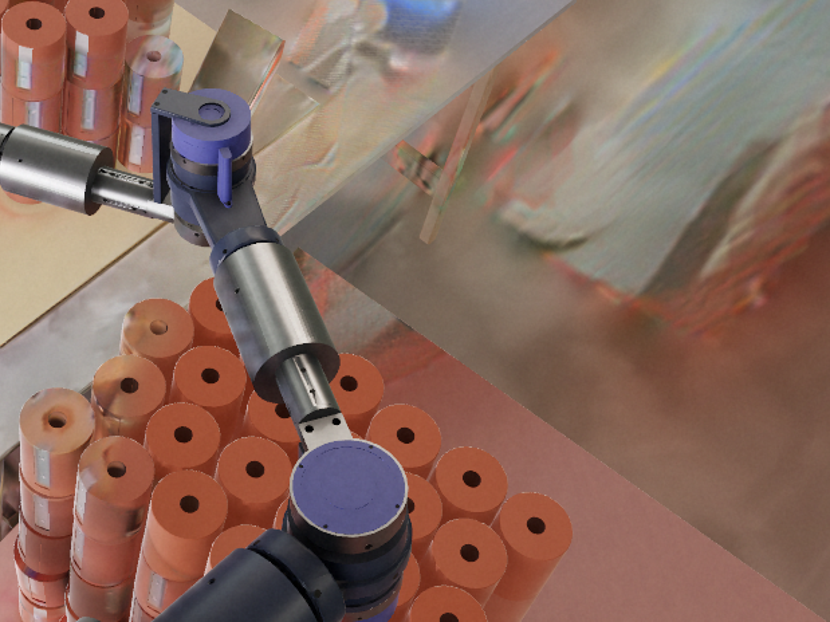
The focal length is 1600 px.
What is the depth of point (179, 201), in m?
1.525
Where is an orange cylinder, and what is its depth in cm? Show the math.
Position in the image: (173, 526)
Opposite edges: (174, 580), (196, 470)
Span in the image = sqrt((196 - 174)^2 + (580 - 470)^2) = 112 px
Physical span: about 12.3 cm
Depth = focal length * physical span / span in the image = 1600 * 12.3 / 112 = 175.7 cm
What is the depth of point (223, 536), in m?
1.608
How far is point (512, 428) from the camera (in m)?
2.319
